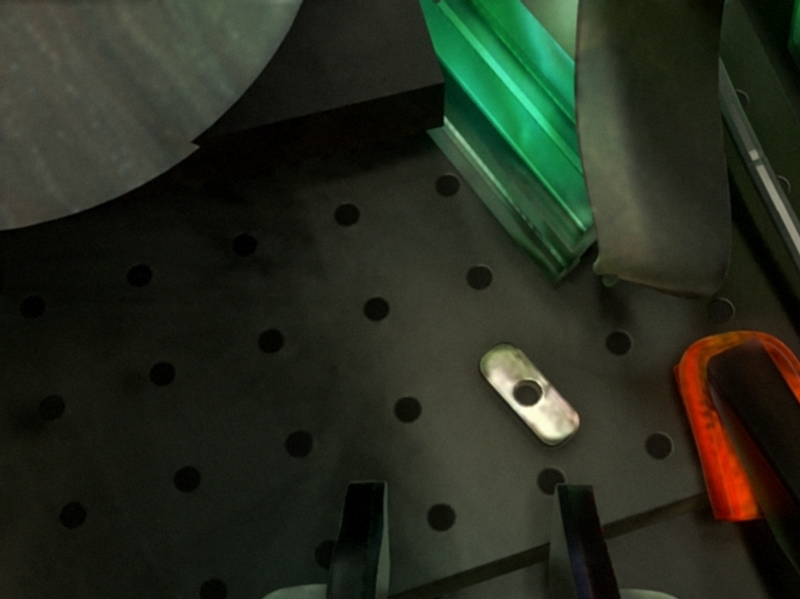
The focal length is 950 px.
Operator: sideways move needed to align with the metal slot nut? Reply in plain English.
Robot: 0.021 m right, roughly.
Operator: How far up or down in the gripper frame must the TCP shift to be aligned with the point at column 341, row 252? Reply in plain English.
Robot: About 0.029 m up.
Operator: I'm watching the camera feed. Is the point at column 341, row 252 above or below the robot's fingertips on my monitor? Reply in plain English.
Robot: The point at column 341, row 252 appears above the robot's fingertips in the picture.
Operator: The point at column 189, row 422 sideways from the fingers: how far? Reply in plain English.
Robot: I'd say 0.062 m left.
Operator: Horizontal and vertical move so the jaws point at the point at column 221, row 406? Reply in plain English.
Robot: Go 0.055 m left and 0.001 m up.
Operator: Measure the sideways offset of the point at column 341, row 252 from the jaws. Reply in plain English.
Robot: 0.028 m left or so.
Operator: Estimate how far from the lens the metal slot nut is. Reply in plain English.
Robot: The depth is 0.211 m.
